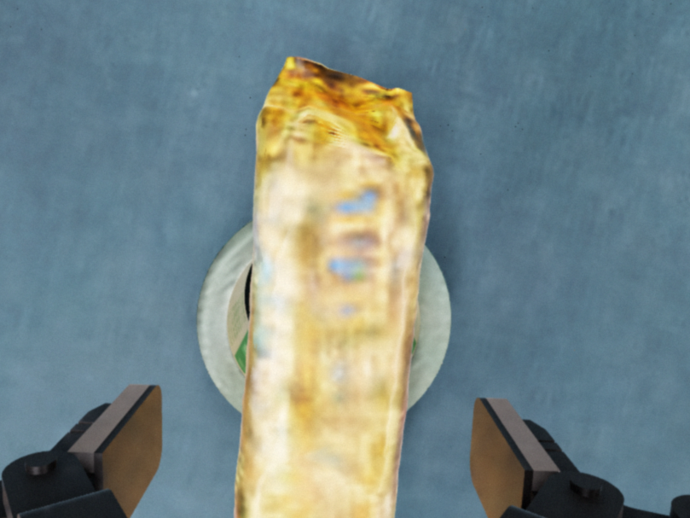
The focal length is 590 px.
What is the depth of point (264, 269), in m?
0.178
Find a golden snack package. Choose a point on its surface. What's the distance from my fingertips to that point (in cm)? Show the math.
Where the fingertips would meet: pixel (316, 422), depth ~ 14.9 cm
Golden snack package: pixel (316, 322), depth ~ 18.0 cm
Ahead = object depth - fingertip depth = 18.0 - 14.9 = 3.1 cm
Right of the fingertips ~ 0.0 cm
Down from the fingertips ~ -2.2 cm
Distance = sqrt(ahead**2 + right**2 + down**2) = sqrt(3.1**2 + 0.0**2 + (-2.2)**2) = 3.8 cm
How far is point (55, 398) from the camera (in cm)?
28.5
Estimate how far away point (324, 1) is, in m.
0.252
